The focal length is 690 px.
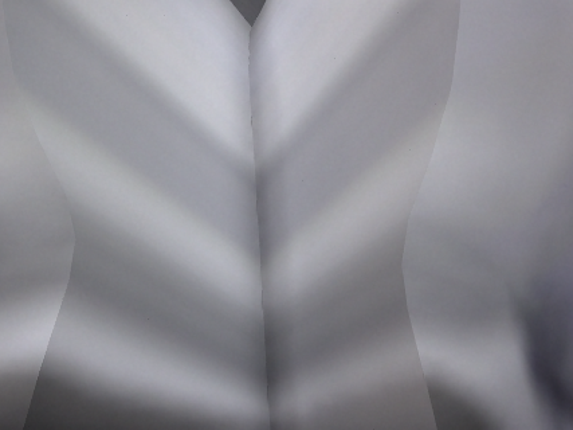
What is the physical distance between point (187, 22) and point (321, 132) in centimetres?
2.5

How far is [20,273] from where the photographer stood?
6.1 centimetres

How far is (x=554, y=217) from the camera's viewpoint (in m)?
0.06

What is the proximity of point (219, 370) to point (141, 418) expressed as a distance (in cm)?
1.4

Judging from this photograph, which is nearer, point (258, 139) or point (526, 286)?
point (526, 286)

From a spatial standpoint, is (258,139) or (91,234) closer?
(91,234)

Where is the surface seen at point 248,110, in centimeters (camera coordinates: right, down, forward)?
(-0.5, -1.4, 9.6)

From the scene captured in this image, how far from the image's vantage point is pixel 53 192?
6.1cm

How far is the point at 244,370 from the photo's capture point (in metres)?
0.08

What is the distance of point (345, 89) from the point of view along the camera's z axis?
7.1cm

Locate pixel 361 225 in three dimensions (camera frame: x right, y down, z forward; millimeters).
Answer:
(7, 1, 65)

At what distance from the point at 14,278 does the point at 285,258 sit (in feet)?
0.10

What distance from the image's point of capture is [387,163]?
2.45 inches

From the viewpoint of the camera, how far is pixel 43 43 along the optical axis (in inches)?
2.52

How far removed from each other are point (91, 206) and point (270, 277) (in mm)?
28

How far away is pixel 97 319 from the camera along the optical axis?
61mm

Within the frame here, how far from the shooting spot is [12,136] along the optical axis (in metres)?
0.06

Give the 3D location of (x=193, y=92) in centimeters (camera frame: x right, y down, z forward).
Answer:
(-1.1, -1.5, 8.5)

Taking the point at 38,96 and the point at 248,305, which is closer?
the point at 38,96
